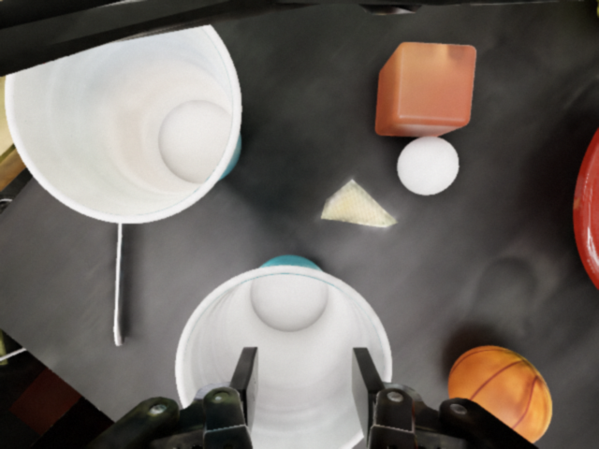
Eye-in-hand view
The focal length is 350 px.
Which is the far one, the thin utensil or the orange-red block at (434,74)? the thin utensil
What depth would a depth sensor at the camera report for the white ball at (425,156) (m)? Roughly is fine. Somewhere near 0.22 metres.
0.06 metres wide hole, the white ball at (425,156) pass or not Yes.
